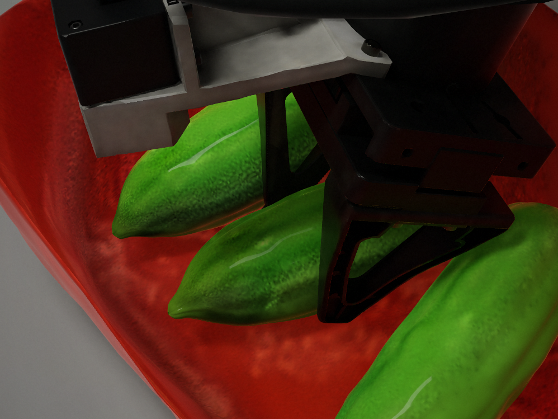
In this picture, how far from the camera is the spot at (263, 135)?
I'd say 12.7 in.
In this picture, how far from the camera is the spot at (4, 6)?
I'd say 21.6 in.
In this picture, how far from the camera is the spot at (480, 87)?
I'd say 10.1 in.
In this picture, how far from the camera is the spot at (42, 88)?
I'd say 13.5 in.
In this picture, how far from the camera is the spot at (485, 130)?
I'd say 9.5 in.
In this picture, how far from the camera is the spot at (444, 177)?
I'd say 9.5 in.
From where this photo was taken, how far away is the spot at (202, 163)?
13.5 in, roughly.
